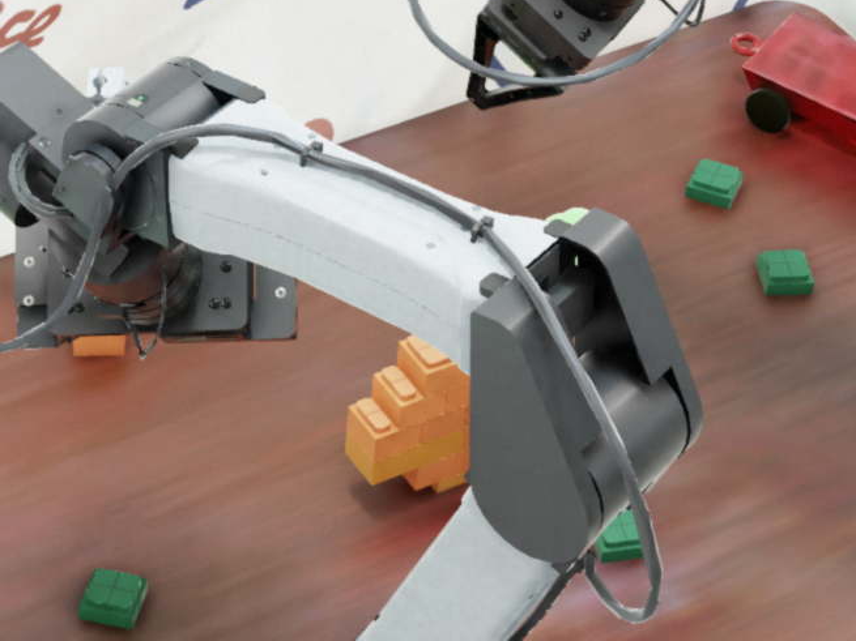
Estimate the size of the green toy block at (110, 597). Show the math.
True span ≈ 3.3 cm
Edges: (85, 592), (142, 604)
Span in the image = sqrt((142 - 85)^2 + (604 - 592)^2) = 58 px
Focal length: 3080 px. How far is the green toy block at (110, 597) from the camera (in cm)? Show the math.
Depth = focal length * true span / span in the image = 3080 * 3.3 / 58 = 175.2 cm
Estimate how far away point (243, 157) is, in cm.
136.8
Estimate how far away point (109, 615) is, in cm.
172.9
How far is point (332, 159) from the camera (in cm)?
135.7
